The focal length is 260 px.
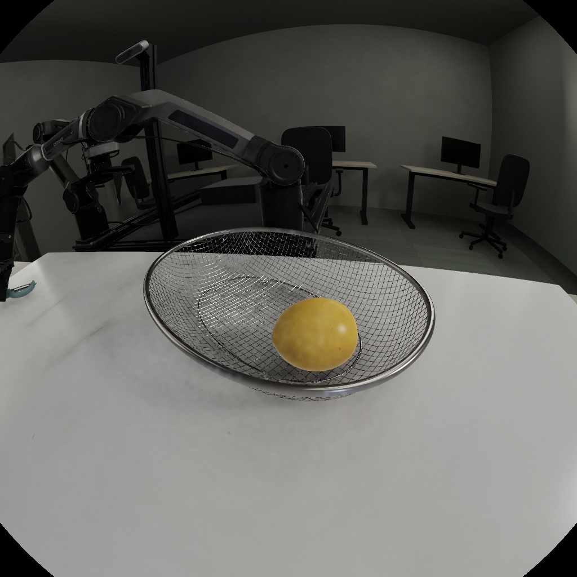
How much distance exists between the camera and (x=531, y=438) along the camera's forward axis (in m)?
0.115

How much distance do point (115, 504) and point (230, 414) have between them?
0.388 feet

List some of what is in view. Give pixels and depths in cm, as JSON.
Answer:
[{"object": "silver wire mesh basket", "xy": [295, 390], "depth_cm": 12.1}, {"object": "yellow lemon", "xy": [329, 337], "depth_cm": 16.9}]

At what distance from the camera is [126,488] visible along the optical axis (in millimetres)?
115

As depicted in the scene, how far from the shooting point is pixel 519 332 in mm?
221

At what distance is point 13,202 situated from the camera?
252 mm

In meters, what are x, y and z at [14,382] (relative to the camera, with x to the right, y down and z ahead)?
(-0.347, 0.119, 0.173)

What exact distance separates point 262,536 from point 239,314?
0.747 feet

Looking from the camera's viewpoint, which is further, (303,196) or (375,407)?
(303,196)

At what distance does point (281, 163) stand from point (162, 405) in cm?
34.5

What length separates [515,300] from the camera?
0.901 feet

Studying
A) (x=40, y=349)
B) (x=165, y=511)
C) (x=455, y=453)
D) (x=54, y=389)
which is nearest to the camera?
(x=165, y=511)

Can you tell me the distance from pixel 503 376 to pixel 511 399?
28 millimetres

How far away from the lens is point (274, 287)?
339 mm

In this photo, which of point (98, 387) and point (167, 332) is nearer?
point (167, 332)

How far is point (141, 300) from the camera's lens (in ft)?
1.073

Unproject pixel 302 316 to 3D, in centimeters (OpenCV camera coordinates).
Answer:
(1.0, 1.9, 17.6)

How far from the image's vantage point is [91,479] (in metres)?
0.113
